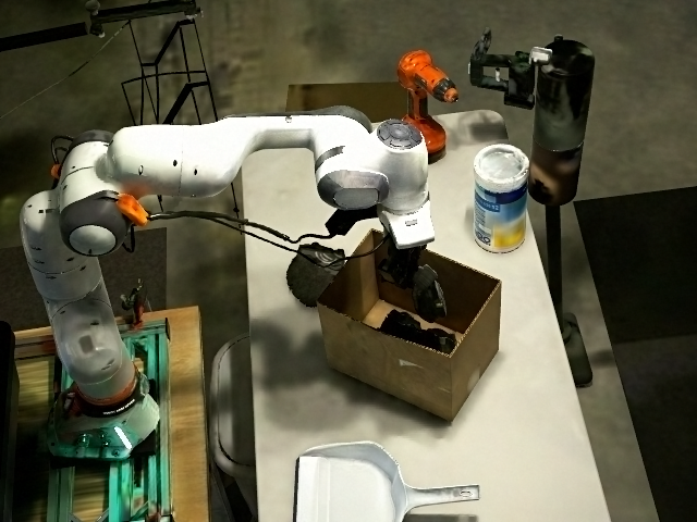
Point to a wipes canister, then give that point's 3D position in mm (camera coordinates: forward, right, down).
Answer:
(503,226), at (2307, 312, -69)

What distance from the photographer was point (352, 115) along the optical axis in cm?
183.5

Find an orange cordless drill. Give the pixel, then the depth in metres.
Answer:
(411, 67), 2.394 metres

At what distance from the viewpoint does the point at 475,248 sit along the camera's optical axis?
2.387 meters

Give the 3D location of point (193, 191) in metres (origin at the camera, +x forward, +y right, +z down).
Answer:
(1.741, -0.235, -0.105)

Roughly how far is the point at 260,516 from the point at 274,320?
0.432 meters

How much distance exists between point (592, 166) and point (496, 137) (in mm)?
1187

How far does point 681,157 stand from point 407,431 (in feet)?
6.368

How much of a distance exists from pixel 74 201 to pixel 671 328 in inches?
80.36

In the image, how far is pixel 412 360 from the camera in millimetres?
2032

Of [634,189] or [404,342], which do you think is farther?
[634,189]

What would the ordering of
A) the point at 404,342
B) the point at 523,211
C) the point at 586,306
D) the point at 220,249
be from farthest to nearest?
the point at 220,249 → the point at 586,306 → the point at 523,211 → the point at 404,342

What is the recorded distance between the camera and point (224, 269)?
3.535 metres

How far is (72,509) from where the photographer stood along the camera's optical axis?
2224 millimetres

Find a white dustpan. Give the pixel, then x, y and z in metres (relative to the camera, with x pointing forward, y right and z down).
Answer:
[322,493], at (2.047, -0.046, 0.414)

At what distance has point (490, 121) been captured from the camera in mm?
2622

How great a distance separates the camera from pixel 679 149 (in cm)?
370.4

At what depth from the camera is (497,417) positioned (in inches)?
83.68

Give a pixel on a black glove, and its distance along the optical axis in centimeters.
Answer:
[420,285], 200.3 centimeters

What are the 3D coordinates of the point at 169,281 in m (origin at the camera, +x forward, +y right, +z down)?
(3.523, -0.549, 0.062)

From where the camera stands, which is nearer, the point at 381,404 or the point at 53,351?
the point at 381,404
